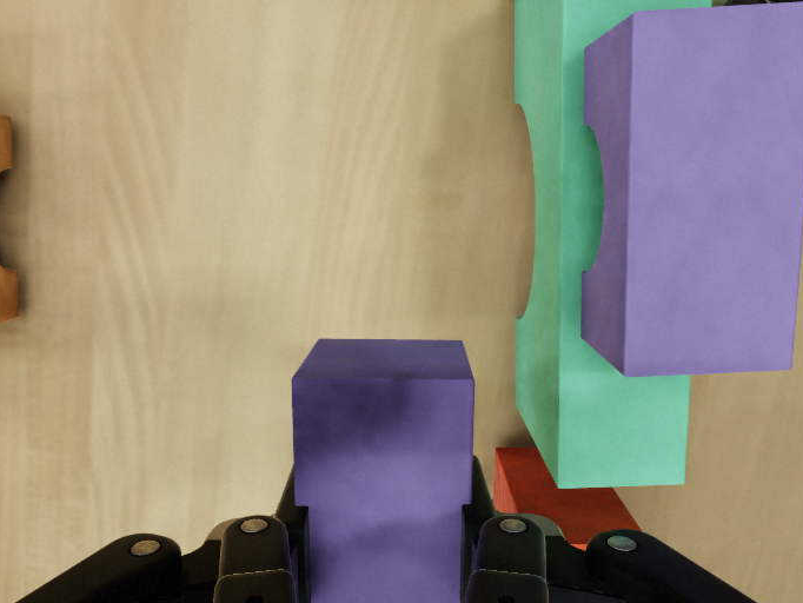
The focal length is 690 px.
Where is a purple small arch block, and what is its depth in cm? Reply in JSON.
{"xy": [654, 305], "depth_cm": 14.7}
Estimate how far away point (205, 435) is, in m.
0.274
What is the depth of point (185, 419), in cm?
27.3
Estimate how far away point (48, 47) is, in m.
0.242
